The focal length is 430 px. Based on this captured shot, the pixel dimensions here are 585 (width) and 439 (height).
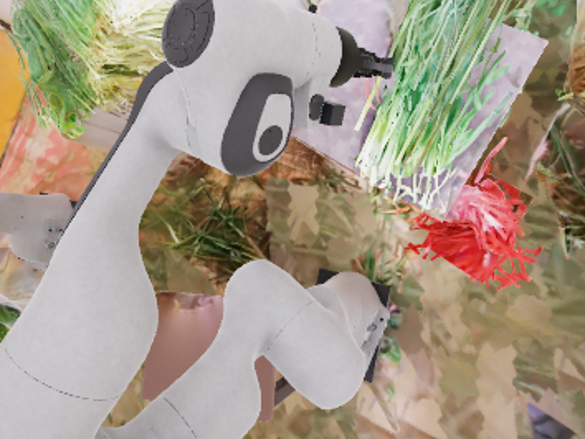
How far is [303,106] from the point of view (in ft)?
1.538

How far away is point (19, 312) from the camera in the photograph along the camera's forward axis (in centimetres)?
102.2

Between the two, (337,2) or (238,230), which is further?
(238,230)

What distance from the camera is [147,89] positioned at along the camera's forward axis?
457 millimetres

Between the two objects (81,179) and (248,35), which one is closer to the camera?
(248,35)

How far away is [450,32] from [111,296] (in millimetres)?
664

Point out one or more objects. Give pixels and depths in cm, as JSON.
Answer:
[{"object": "greyish-purple slab", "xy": [526, 50], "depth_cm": 67.1}]

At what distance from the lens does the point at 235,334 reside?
0.635 meters

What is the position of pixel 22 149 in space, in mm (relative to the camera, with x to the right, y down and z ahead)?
(-879, -246, 1494)

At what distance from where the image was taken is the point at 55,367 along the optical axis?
376 millimetres

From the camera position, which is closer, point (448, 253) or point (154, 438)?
point (154, 438)

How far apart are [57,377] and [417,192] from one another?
21.66 inches

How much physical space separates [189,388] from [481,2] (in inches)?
28.80

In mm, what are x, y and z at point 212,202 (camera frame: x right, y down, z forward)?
(-209, -56, 1192)

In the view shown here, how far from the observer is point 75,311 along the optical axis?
0.383 meters

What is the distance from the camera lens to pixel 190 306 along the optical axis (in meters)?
0.980

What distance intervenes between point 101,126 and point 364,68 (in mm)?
669

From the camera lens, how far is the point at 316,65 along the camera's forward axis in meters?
0.433
